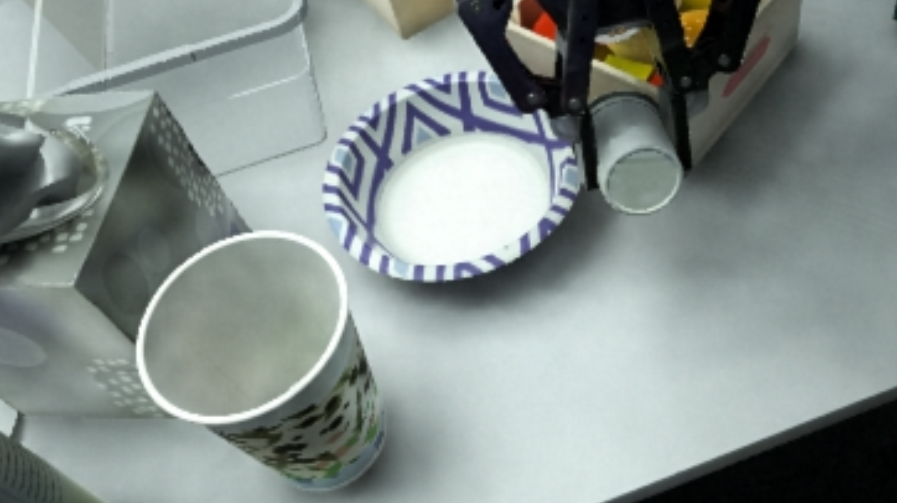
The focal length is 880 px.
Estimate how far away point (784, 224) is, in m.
0.471
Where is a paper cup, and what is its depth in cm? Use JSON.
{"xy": [278, 367], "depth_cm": 43.9}
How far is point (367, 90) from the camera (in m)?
0.592
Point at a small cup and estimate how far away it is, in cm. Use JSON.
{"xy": [630, 157], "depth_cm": 39.1}
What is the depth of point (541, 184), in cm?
51.4
